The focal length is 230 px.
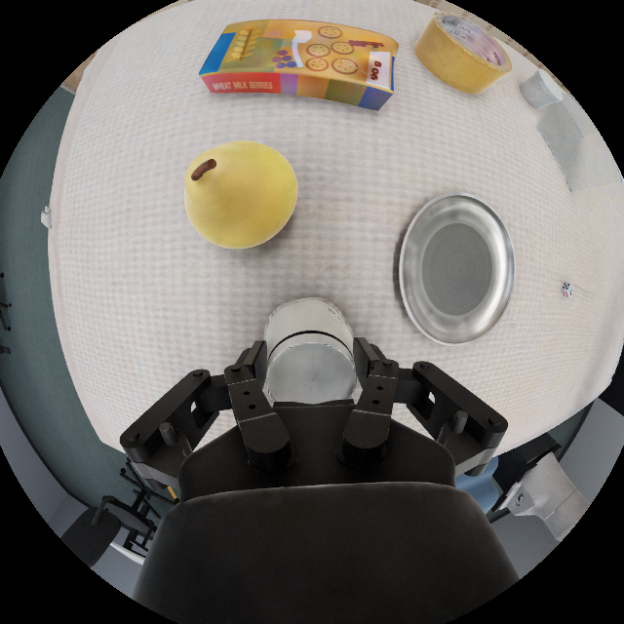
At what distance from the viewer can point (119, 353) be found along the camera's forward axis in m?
0.20

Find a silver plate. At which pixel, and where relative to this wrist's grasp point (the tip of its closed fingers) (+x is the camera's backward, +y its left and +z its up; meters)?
(450,277), offset (-0.032, -0.126, 0.059)

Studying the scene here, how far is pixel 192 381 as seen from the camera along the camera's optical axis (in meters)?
0.09

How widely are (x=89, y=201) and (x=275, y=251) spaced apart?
231 millimetres

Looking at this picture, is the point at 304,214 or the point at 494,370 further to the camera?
the point at 494,370

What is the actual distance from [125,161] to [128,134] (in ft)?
0.11

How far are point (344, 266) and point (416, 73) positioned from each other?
226 mm

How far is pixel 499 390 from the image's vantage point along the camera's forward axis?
0.22 meters

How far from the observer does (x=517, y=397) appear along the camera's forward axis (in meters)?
0.23

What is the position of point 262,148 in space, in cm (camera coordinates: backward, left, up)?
(-10.7, 2.8, 9.1)

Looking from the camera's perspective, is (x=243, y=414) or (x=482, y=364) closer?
(x=243, y=414)

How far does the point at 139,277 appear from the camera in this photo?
178 millimetres

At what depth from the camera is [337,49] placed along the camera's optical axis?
9.8cm

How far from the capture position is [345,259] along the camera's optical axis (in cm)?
18.0

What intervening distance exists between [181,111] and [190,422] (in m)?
0.25

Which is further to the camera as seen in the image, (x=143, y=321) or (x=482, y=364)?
(x=482, y=364)

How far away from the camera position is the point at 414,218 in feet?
0.52

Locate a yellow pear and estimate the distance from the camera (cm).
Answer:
[224,185], 9.1 cm

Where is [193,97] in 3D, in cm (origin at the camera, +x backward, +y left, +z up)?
(-13.3, 11.2, 20.4)
